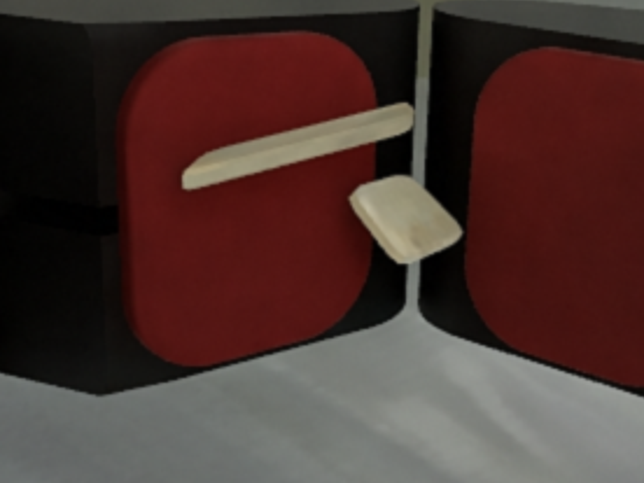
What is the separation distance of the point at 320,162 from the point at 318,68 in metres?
0.01

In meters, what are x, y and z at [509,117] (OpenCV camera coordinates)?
(0.020, -0.013, 0.120)

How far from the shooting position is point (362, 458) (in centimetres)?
29.0

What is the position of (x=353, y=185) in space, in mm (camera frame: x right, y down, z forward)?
(4, -6, 126)

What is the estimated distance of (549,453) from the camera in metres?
0.29

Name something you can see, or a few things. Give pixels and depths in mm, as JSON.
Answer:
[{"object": "pale beige stick", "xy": [222, 159], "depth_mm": 112}]

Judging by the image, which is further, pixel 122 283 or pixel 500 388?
pixel 500 388

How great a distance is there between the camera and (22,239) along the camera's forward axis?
0.12 metres

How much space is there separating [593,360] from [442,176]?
0.03 m

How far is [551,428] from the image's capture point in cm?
30.1

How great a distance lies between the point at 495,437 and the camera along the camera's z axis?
298mm

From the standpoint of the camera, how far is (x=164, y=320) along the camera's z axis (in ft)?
0.38

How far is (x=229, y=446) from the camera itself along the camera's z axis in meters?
0.29

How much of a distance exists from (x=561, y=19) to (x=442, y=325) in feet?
0.13

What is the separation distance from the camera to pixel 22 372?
0.403ft
